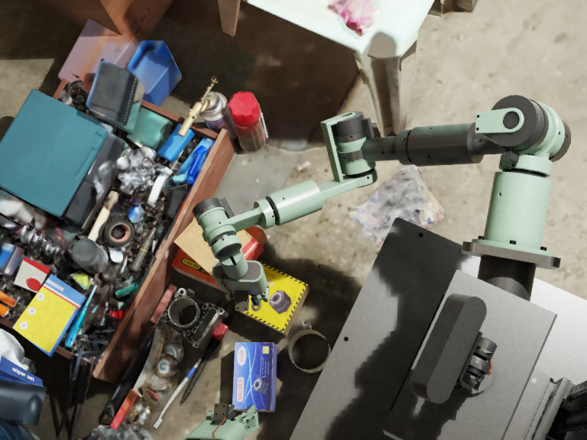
Find the depth of pixel (x=144, y=402).
1: 4.1ft
2: 2.3ft
3: 7.4ft
4: 13.3ft
=> 3
Camera-to-pixel (x=556, y=149) range?
1: 5.3ft
2: 3.3ft
=> 1
Find the distance between the grey engine cylinder block at pixel (x=203, y=333) and the camera.
1: 3.5ft
2: 7.3ft
=> 2
What's the range from the camera to the dark grey box at pixel (x=121, y=88)?
1: 5.0ft
2: 7.4ft
=> 2
What is the distance between the dark grey box at pixel (x=121, y=88) and the grey engine cylinder block at pixel (x=203, y=333), measured point to point?
1: 2.8ft
2: 1.9ft
=> 2
How far is the blue box at pixel (x=247, y=369) from me, looking through this camera?
1: 7.2ft
2: 13.7ft
3: 49.3ft
4: 26.0ft
=> 1
Camera distance of pixel (x=332, y=25)?
1: 13.4ft
2: 6.5ft
=> 2
